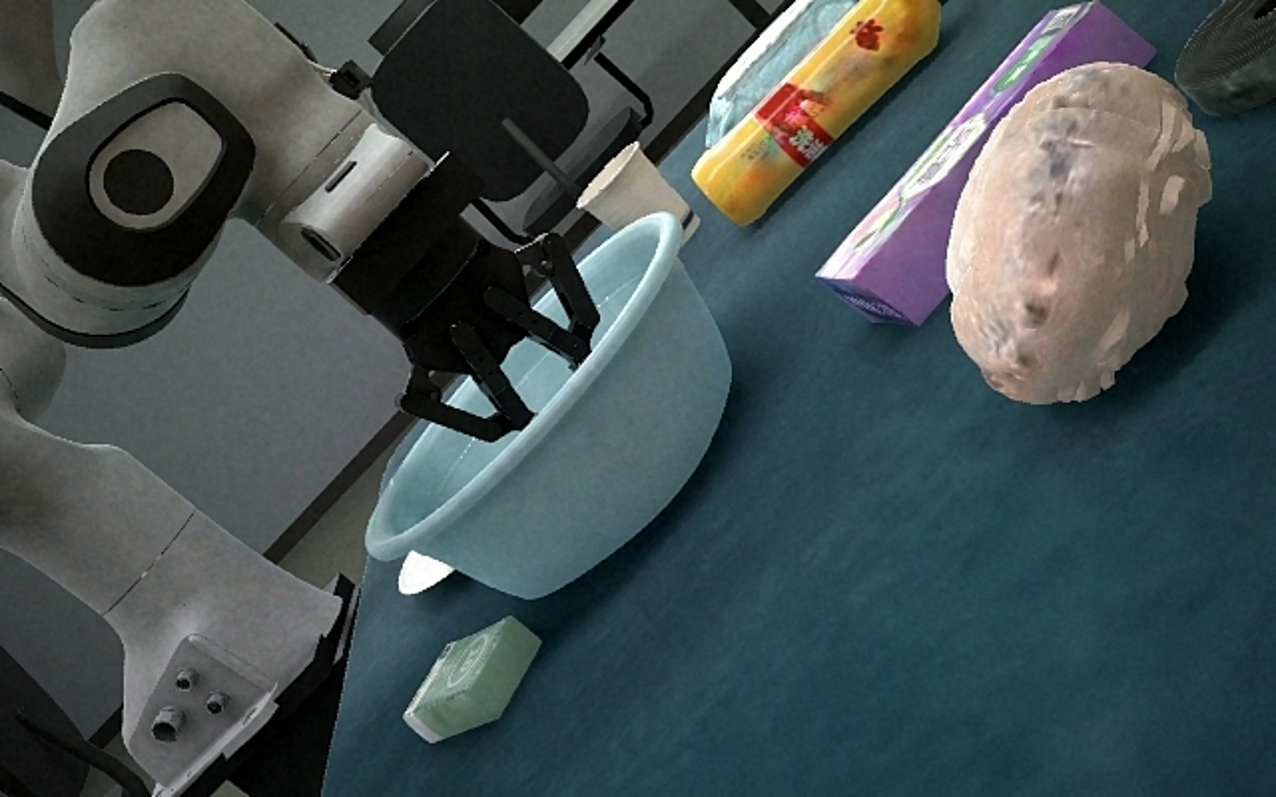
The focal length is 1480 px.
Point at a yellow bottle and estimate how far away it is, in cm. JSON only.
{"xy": [846, 84], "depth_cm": 103.1}
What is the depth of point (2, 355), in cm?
113.1
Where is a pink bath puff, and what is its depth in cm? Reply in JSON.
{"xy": [1117, 150], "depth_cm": 48.2}
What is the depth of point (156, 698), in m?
1.153
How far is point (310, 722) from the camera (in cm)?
115.6
